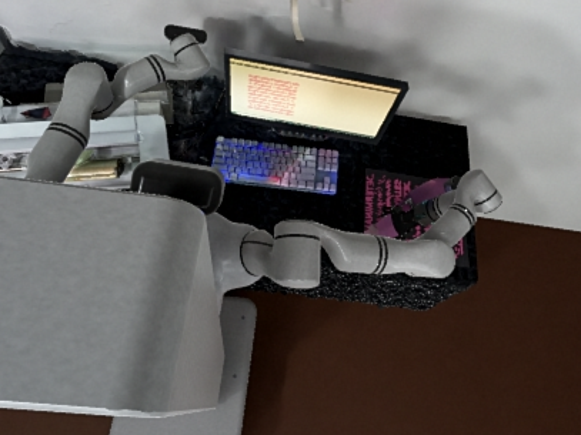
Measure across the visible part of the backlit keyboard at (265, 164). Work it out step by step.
Actual span ≈ 35.5 cm
Endpoints: (212, 158), (336, 172)
Span in the image = √((336 − 212)² + (172 − 158)²) = 125 px
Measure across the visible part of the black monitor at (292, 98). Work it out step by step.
Actual span ≈ 43.8 cm
Endpoints: (225, 85), (392, 117)
Span in the image = √((392 − 225)² + (117 − 85)²) = 170 px
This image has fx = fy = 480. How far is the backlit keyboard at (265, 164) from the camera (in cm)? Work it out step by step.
Depth = focal length × actual span ÷ span in the image = 480 × 35.5 ÷ 125 = 136.3 cm
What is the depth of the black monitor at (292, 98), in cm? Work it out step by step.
Depth = focal length × actual span ÷ span in the image = 480 × 43.8 ÷ 170 = 123.7 cm
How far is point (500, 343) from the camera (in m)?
2.062
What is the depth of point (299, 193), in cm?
136.6
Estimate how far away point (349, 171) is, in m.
1.426
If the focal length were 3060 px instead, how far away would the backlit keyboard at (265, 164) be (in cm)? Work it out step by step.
Depth = focal length × actual span ÷ span in the image = 3060 × 35.5 ÷ 125 = 869.0 cm
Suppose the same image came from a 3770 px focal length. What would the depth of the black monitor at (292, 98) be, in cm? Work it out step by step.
Depth = focal length × actual span ÷ span in the image = 3770 × 43.8 ÷ 170 = 971.3 cm
